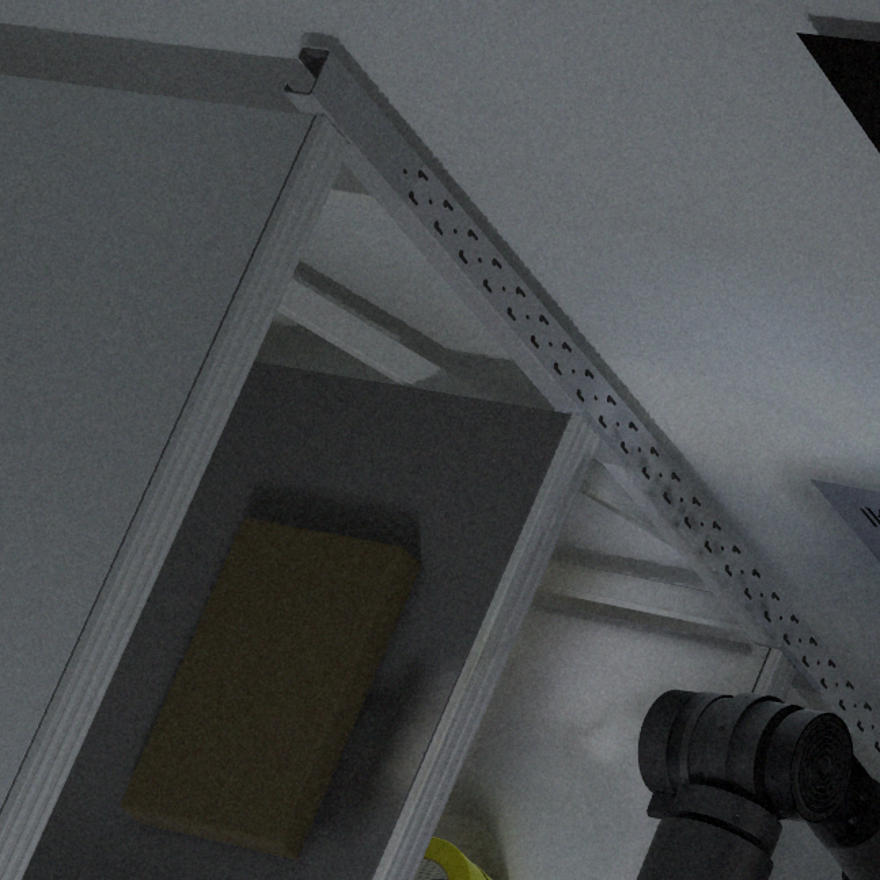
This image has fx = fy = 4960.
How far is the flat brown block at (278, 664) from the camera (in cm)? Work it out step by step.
True size ≈ 30.7 cm
Opposite edges: (205, 838), (334, 533)
Size in pixels = √((334 - 205)² + (838 - 533)²) = 331 px
Depth = focal length · true size / size in pixels = 4960 · 30.7 / 331 = 460.0 cm
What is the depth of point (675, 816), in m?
4.18
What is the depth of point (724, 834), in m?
4.11
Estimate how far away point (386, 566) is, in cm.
446.9
